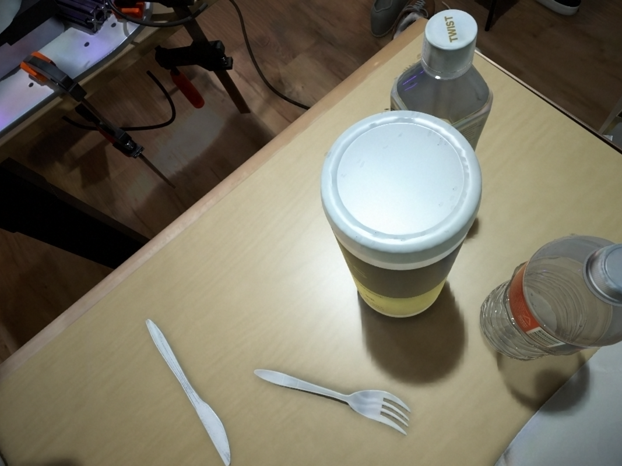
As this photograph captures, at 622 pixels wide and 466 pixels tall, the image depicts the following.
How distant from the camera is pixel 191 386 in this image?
1.355 ft

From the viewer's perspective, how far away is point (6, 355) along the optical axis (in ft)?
4.333

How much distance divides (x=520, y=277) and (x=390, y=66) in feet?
1.079

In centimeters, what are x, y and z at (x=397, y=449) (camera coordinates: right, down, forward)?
(7.5, 18.8, 36.4)

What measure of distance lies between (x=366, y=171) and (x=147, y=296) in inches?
12.87

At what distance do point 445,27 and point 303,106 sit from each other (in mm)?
1220

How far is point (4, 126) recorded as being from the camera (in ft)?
1.650

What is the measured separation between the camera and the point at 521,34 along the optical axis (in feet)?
4.466

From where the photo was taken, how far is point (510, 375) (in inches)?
14.42

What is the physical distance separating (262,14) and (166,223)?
86.5 centimetres

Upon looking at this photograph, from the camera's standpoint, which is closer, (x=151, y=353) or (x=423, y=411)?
(x=423, y=411)

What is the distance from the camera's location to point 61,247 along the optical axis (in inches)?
30.63

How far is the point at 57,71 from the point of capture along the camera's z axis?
0.462 meters

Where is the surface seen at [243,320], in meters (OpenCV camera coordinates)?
(-0.067, 0.087, 0.429)

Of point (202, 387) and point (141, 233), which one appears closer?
point (202, 387)

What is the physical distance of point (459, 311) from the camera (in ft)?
1.286

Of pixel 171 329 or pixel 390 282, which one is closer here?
pixel 390 282
